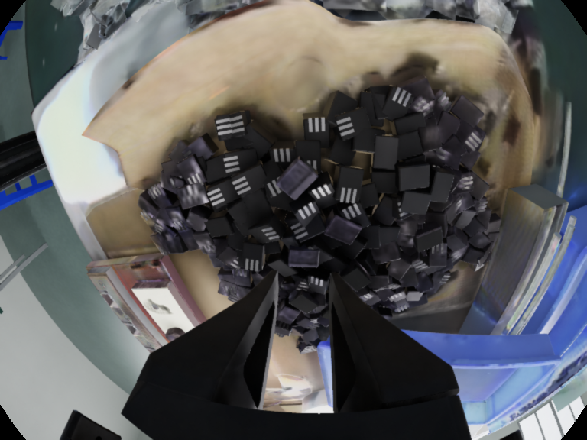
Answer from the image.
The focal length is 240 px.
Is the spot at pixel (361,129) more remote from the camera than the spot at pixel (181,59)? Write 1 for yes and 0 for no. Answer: 1
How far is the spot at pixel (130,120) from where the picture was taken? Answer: 104mm from the camera.
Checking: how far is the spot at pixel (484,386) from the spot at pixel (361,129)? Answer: I'd say 290mm.
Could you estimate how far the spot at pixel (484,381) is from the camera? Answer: Maybe 152mm.
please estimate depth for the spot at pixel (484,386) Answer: About 155mm from the camera.
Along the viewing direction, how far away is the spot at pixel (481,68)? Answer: About 89mm from the camera.
